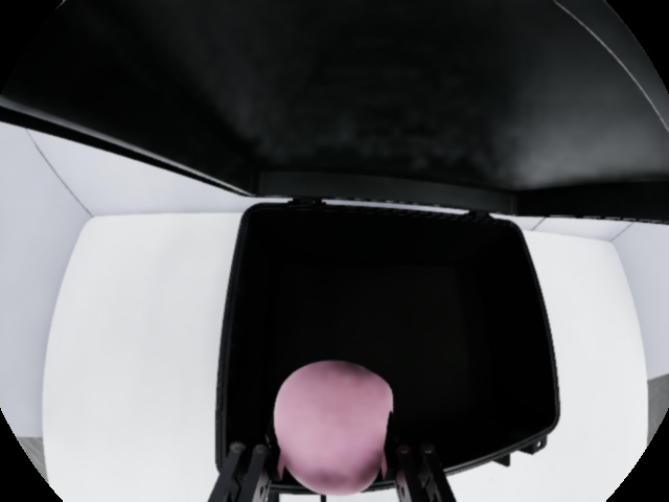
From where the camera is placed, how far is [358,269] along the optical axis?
0.28m

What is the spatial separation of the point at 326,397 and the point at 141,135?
0.349 feet

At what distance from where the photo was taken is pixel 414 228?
0.23 m

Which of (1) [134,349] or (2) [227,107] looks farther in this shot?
(1) [134,349]

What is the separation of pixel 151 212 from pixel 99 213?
12.8cm

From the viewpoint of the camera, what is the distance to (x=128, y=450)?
0.511ft

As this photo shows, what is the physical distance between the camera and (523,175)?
0.484 feet

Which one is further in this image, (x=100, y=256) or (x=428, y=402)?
(x=100, y=256)

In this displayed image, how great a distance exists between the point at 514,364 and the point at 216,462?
0.905ft

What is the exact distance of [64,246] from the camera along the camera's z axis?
0.814ft

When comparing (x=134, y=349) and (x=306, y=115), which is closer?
(x=306, y=115)

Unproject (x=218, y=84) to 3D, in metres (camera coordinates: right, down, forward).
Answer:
(-0.038, -0.055, 0.065)

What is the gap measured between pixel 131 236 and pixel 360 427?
380 millimetres

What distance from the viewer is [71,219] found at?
261mm

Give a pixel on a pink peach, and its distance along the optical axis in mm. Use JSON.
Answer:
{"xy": [339, 412], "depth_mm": 80}

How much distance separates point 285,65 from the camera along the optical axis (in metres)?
0.06

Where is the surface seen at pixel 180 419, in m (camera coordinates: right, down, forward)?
(-0.162, 0.177, 0.191)

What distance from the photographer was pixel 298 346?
0.769 feet
